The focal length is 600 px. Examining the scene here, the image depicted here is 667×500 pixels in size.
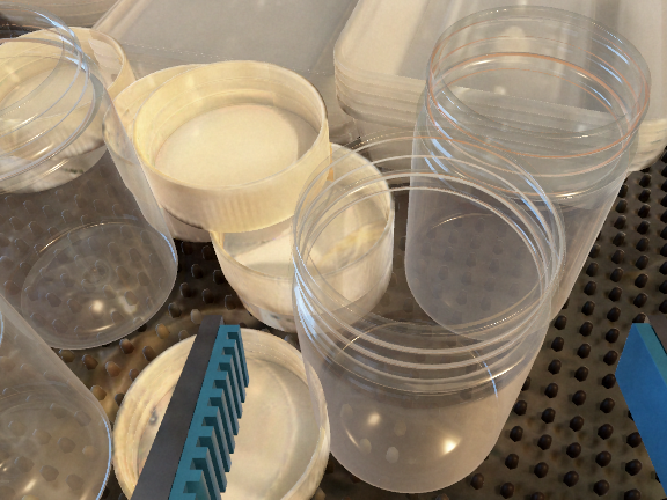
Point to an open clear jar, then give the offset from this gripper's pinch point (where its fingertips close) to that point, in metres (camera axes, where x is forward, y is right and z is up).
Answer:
(460, 394), offset (0.000, 0.006, -0.009)

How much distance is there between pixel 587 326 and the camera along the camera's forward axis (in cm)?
21.0

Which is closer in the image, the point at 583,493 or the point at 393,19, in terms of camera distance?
the point at 583,493

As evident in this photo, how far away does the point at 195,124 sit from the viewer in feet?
0.715

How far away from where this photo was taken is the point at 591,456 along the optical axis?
188 millimetres

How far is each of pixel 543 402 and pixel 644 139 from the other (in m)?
0.094

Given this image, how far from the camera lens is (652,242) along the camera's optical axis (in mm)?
238

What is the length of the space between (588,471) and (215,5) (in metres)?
0.251

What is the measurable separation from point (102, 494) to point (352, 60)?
17.1 centimetres

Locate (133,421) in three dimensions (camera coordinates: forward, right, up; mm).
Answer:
(187, -61, -52)

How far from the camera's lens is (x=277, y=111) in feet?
0.723

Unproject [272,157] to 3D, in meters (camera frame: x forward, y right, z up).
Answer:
(0.206, -0.021, 0.031)

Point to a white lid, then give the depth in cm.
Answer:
(232,148), 21.0 cm

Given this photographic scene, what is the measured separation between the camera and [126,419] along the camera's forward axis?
182 mm

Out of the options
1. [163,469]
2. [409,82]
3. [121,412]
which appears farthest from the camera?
[409,82]

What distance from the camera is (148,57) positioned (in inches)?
10.16

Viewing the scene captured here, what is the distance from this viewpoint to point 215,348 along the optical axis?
0.374ft

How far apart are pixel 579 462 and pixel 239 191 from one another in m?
0.136

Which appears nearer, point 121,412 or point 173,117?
point 121,412
